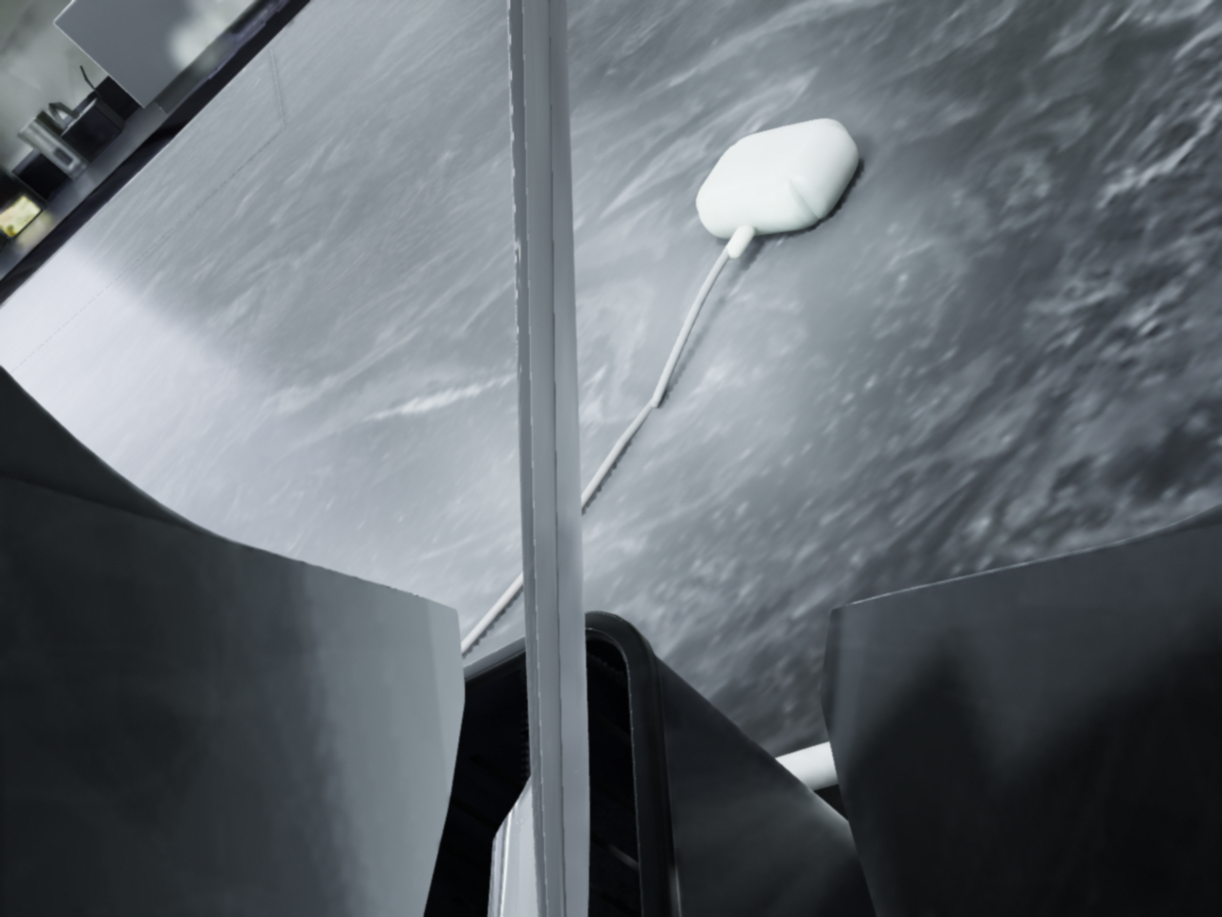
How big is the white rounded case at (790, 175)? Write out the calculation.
True span ≈ 5.9 cm
Opposite edges: (699, 216), (856, 146)
Span in the image = √((856 − 699)² + (216 − 146)²) = 172 px
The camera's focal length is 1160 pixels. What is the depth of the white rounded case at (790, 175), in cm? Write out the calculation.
Distance from the camera = focal length × true span ÷ span in the image = 1160 × 5.9 ÷ 172 = 39.8 cm
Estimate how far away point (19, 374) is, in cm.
116.3
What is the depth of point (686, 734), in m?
0.140
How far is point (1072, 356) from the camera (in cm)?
28.3
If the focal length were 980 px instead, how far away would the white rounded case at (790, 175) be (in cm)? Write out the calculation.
Distance from the camera = focal length × true span ÷ span in the image = 980 × 5.9 ÷ 172 = 33.6 cm
